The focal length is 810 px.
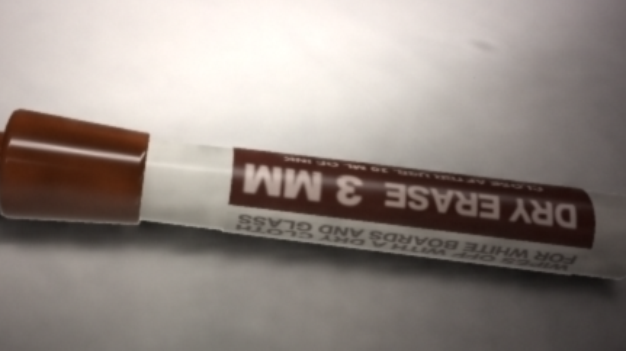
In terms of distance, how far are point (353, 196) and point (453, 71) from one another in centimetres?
9.5

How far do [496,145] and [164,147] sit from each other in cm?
9.1

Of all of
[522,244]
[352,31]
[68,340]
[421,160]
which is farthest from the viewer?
[352,31]

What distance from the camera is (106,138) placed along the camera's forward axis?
14.0cm

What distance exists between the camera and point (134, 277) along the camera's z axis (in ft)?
0.459

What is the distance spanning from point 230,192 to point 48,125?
3.3 centimetres

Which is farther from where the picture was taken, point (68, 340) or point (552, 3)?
point (552, 3)

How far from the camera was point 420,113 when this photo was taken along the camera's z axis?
206 millimetres

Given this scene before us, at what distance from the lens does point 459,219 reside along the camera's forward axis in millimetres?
149

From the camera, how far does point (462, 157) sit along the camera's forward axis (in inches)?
7.60

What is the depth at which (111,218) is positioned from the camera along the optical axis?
142 millimetres

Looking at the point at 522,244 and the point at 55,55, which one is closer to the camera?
the point at 522,244

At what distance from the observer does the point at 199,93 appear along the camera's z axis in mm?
193

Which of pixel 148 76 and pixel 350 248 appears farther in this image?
pixel 148 76

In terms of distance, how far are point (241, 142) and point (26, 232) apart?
0.177 ft

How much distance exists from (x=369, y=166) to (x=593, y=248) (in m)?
0.044

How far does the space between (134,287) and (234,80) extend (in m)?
0.078

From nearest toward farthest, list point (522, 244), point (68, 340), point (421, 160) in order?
point (68, 340) → point (522, 244) → point (421, 160)

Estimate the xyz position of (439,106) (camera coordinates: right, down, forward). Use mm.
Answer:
(32, -18, 211)

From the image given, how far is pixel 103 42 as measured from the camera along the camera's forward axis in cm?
20.4

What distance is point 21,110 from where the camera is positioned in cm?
14.0

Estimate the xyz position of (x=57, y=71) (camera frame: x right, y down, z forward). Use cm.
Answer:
(-6.0, -2.4, 18.9)

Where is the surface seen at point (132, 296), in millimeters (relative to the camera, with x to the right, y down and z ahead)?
(-31, 21, 136)
